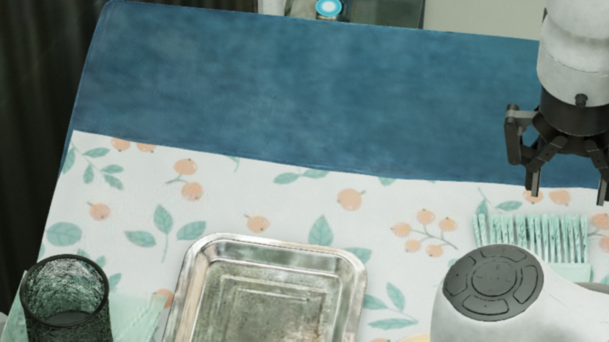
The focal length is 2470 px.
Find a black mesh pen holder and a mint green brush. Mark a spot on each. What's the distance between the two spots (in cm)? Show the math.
Black mesh pen holder: pixel (86, 322), depth ~ 235.3 cm
Mint green brush: pixel (560, 269), depth ~ 251.0 cm
Difference in the image plane ~ 46.5 cm
Depth difference = 251.0 - 235.3 = 15.7 cm
Total distance = sqrt(difference in the image plane**2 + depth difference**2) = sqrt(46.5**2 + 15.7**2) = 49.1 cm
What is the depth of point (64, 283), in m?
2.494
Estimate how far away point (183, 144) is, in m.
2.617
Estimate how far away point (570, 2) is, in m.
2.142
